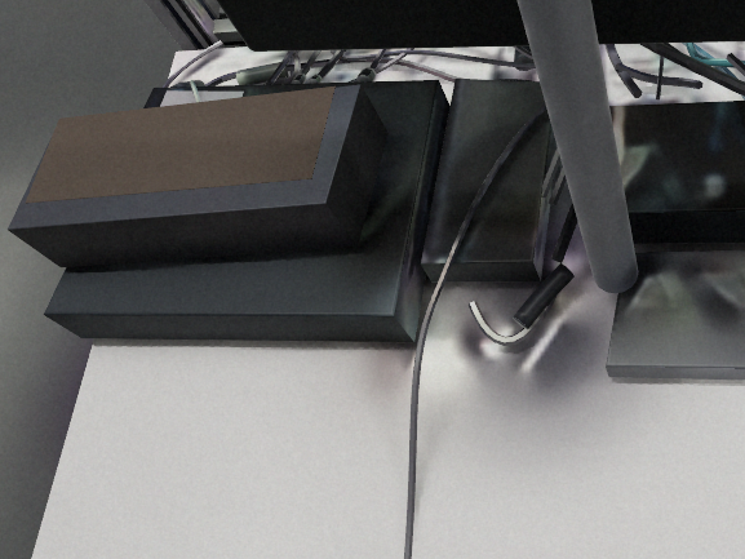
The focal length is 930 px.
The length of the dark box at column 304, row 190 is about 257 millimeters.
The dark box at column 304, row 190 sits 625 millimeters from the camera.
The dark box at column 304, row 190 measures 113 millimeters across.
